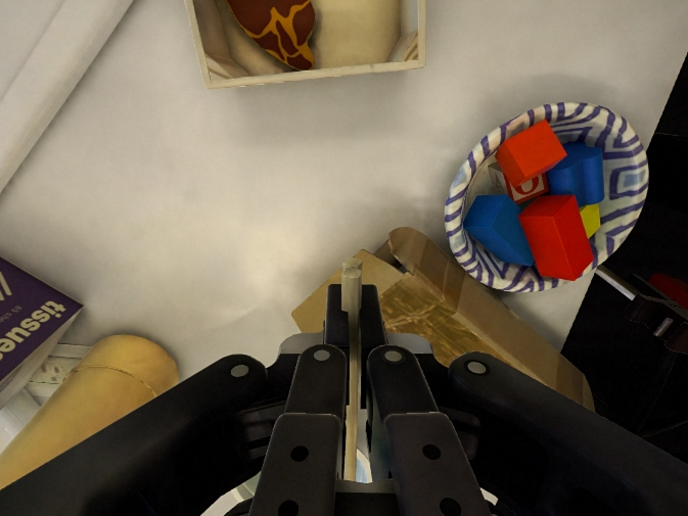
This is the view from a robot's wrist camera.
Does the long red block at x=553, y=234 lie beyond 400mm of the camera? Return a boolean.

false

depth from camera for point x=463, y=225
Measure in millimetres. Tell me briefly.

The depth is 298mm.

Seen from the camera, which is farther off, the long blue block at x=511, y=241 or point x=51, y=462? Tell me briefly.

The long blue block at x=511, y=241 is more distant.

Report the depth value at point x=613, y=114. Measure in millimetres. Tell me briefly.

Around 257mm.

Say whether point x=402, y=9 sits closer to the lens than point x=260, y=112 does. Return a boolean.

true

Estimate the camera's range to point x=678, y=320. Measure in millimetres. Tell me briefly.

Around 272mm.

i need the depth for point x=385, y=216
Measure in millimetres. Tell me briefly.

Close to 324mm.

